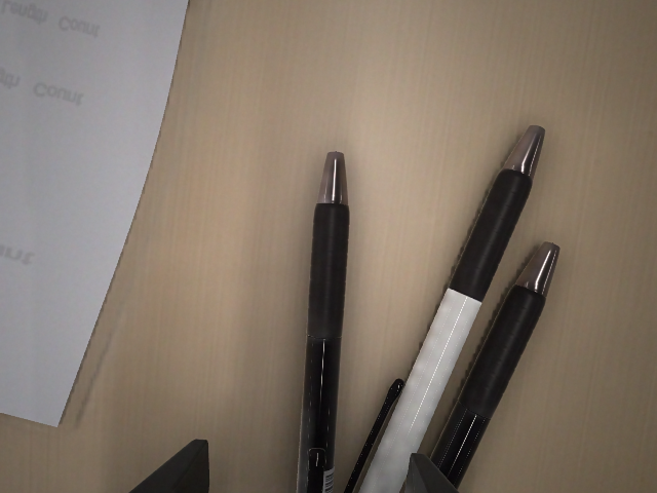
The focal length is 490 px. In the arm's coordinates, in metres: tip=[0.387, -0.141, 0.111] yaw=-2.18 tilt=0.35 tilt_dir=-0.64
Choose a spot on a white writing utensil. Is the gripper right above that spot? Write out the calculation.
White writing utensil: pixel (426, 375)
Spot straight below the gripper: (312, 412)
Offset right in the image ≈ 0.032 m
Offset up in the image ≈ 0.012 m
Image right, in the arm's axes = (cos(yaw), sin(yaw)) = (cos(-2.18), sin(-2.18)) = (-0.572, -0.820)
Image up, in the arm's axes = (-sin(yaw), cos(yaw)) = (0.820, -0.572)
Move = offset right · image right + offset up · image up = 0.032 · (-0.572, -0.820) + 0.012 · (0.820, -0.572) = (-0.008, -0.033) m
Target = tip + move = (0.387, -0.141) + (-0.008, -0.033) = (0.379, -0.174) m
Length of the move = √((-0.008)² + (-0.033)²) = 0.034 m
Lined up (within 0.02 m)? 0.034 ≥ 0.02, so no
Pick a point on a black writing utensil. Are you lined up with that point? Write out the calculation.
Black writing utensil: pixel (334, 268)
Spot straight below the gripper: (312, 412)
Offset right in the image ≈ 0.003 m
Offset up in the image ≈ 0.041 m
Image right, in the arm's axes = (cos(yaw), sin(yaw)) = (cos(-2.18), sin(-2.18)) = (-0.572, -0.820)
Image up, in the arm's axes = (-sin(yaw), cos(yaw)) = (0.820, -0.572)
Move = offset right · image right + offset up · image up = 0.003 · (-0.572, -0.820) + 0.041 · (0.820, -0.572) = (0.032, -0.026) m
Target = tip + move = (0.387, -0.141) + (0.032, -0.026) = (0.419, -0.167) m
Length of the move = √(0.032² + (-0.026)²) = 0.041 m
Lined up (within 0.02 m)? 0.041 ≥ 0.02, so no
